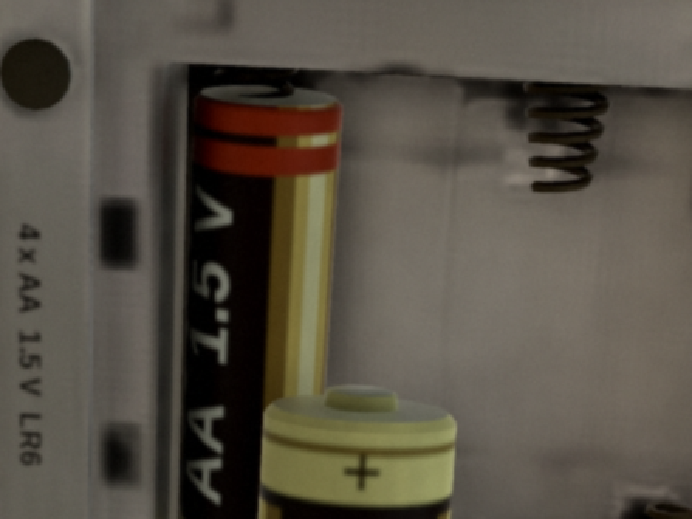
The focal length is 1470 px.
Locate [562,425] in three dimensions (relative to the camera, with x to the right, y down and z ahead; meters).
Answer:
(0.023, 0.018, 0.157)

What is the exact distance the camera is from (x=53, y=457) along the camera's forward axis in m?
0.139

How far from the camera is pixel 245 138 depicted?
0.441 feet

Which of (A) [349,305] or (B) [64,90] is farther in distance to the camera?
(A) [349,305]

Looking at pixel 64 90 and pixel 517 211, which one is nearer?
pixel 64 90

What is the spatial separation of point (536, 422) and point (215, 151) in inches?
1.86

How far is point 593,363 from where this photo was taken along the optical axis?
155 millimetres

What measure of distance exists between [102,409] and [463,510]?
43 millimetres

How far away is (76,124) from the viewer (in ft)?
0.430

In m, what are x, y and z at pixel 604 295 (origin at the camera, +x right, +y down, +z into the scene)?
(0.027, 0.004, 0.154)

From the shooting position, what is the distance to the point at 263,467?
0.106 m

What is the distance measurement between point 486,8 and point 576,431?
5.0 centimetres

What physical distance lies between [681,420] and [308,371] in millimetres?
42

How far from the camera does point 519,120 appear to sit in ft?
0.490

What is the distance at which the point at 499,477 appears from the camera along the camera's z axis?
0.521ft

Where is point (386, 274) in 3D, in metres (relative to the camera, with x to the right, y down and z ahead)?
(0.004, 0.002, 0.154)

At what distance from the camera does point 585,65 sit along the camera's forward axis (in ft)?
0.428

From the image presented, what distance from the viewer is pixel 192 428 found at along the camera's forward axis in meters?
0.144

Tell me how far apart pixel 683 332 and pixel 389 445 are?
62mm

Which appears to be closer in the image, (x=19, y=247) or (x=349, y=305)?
(x=19, y=247)
